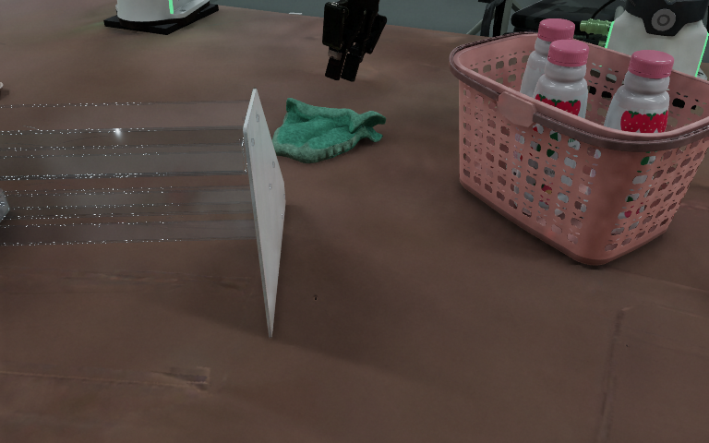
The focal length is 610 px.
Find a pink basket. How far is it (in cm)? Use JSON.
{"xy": [654, 221], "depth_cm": 65.4}
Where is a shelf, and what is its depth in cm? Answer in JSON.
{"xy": [223, 196], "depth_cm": 57.4}
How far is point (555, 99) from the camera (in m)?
0.646
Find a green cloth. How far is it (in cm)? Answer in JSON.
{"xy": [337, 126], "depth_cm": 90.1}
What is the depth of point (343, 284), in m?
0.638
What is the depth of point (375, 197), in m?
0.777
